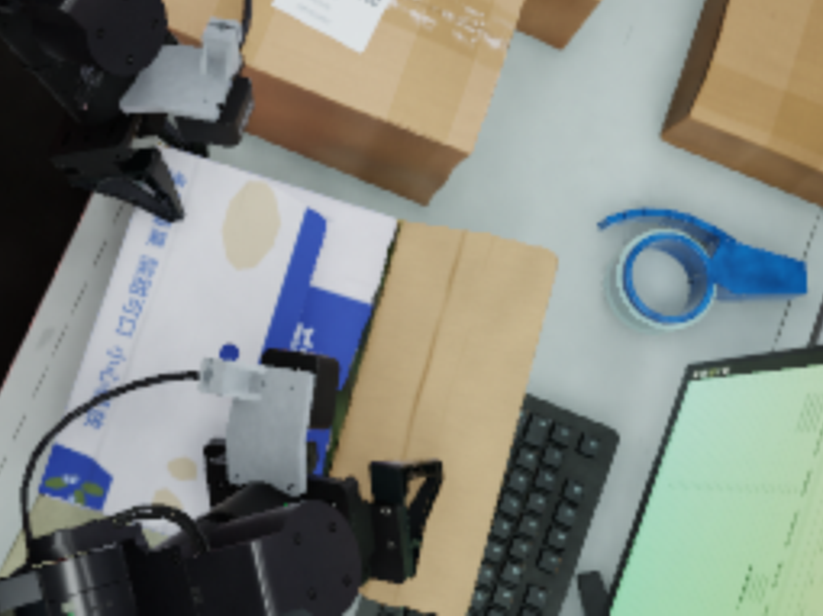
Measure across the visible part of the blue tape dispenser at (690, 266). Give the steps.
True span ≈ 14.8 cm
Edge pixels: (603, 276), (786, 257)
Span in pixels = √((786 − 603)² + (276 − 257)²) = 184 px
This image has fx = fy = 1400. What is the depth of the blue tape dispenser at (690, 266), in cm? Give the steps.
Distance from the camera = focal length × true span ÷ span in pixels = 1400 × 14.8 ÷ 184 = 112.6 cm
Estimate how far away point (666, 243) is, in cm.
115.0
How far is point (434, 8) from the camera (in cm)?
101.8
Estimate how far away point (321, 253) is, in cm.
97.0
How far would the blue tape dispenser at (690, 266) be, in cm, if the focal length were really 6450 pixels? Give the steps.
Distance from the camera = focal length × true span ÷ span in pixels = 6450 × 14.8 ÷ 184 = 518.8 cm
